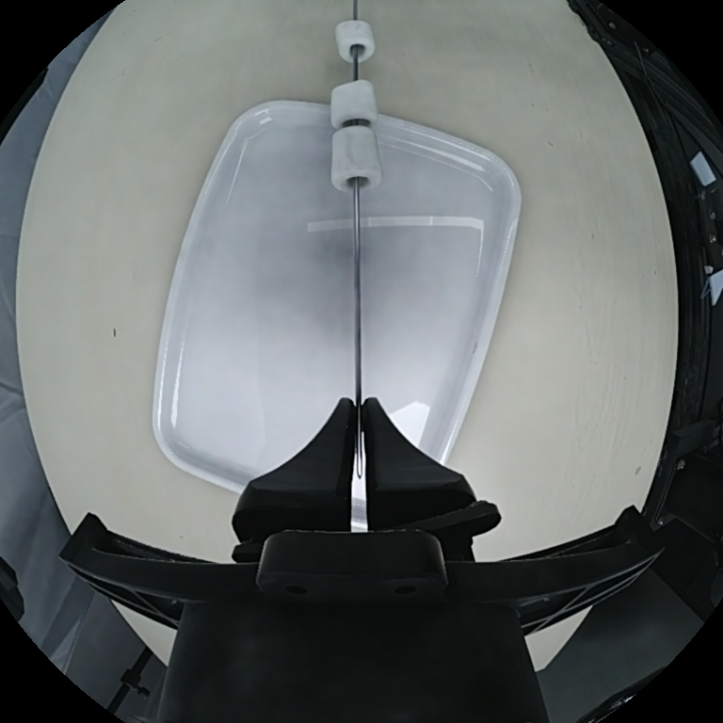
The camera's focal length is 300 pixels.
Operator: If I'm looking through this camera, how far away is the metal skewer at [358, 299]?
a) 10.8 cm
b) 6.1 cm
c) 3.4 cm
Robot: a
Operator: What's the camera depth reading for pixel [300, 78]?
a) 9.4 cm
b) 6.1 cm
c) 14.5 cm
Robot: c
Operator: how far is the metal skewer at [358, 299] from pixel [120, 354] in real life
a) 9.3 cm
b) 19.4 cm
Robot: b
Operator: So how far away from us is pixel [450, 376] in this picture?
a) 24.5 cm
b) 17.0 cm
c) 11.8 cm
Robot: b
